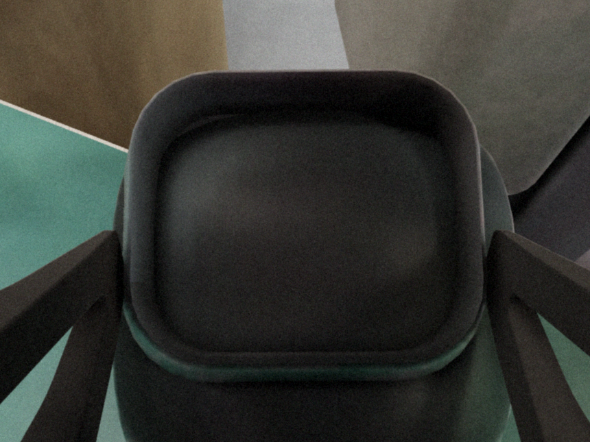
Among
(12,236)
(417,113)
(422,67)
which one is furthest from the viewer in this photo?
(12,236)

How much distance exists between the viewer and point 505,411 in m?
0.143

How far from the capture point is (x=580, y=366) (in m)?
0.260

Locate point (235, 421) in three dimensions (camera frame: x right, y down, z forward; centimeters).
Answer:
(-1.3, 4.4, 12.8)

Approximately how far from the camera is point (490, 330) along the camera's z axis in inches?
5.34

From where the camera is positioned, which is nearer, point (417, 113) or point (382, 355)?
point (382, 355)

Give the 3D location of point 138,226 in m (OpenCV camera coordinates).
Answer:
(-0.033, 0.001, 0.120)

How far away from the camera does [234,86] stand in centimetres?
12.7

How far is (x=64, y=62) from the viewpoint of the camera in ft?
2.000

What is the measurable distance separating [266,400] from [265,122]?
0.213ft

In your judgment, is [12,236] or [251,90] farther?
[12,236]

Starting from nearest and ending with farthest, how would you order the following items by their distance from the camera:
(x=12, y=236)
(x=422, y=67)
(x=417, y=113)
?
1. (x=417, y=113)
2. (x=422, y=67)
3. (x=12, y=236)

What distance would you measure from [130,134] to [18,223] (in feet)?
1.809

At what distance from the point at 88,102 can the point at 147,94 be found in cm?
9.9

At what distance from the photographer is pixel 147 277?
125 mm

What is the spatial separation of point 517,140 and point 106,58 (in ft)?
1.702

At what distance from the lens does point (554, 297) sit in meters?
0.099

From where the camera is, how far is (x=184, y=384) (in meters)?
0.129

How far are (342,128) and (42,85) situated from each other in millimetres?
575

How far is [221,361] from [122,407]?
41mm

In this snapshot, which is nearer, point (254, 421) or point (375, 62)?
point (254, 421)

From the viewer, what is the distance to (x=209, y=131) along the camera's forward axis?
5.57 inches

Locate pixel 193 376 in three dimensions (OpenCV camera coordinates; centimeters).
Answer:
(-2.2, 3.4, 12.4)
